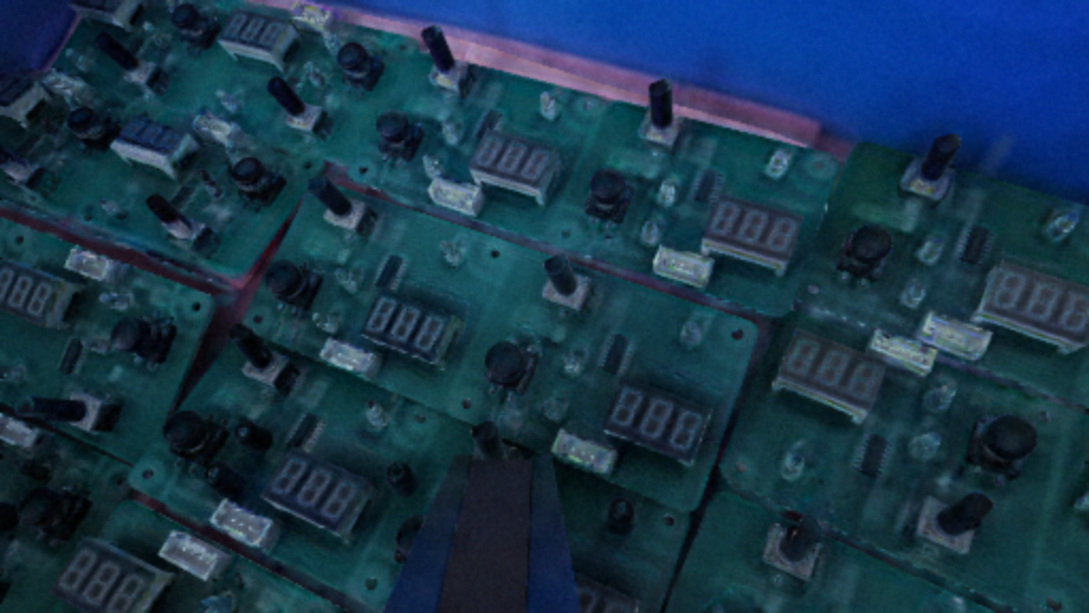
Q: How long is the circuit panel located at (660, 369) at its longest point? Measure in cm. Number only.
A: 13.1
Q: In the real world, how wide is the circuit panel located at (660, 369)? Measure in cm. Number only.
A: 5.0
